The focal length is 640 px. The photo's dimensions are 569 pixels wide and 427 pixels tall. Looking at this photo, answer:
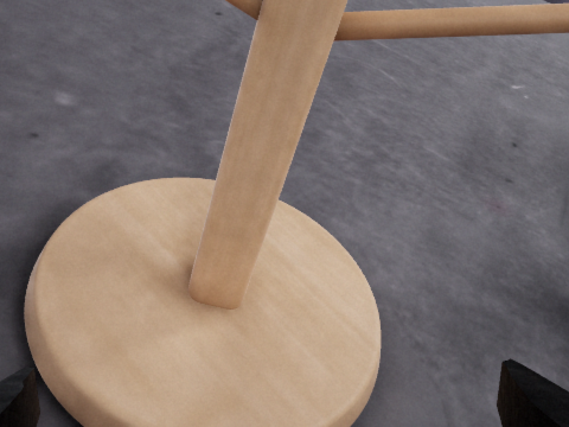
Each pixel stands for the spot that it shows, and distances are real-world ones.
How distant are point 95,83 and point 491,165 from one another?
0.894ft

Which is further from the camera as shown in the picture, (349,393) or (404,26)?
(349,393)

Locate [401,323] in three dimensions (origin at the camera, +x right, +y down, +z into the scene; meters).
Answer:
(0.057, 0.053, 0.317)

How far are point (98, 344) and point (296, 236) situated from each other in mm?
116

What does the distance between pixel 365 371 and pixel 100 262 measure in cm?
12.1

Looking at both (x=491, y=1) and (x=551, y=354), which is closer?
(x=551, y=354)

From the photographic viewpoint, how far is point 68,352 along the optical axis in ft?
0.77

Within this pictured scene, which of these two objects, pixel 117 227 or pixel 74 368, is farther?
pixel 117 227

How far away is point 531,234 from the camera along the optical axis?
1.328 feet

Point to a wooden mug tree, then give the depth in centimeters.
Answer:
(266,335), 26.8 centimeters

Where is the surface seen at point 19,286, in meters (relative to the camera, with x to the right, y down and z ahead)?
(-0.113, 0.031, 0.270)

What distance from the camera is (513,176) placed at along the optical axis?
17.83 inches

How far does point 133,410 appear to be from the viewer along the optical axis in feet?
0.74

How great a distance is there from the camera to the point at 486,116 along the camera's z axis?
1.676ft

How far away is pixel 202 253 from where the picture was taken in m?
0.25

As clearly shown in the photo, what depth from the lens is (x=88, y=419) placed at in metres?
0.23

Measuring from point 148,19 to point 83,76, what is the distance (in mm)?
104

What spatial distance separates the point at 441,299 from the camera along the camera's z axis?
337 millimetres
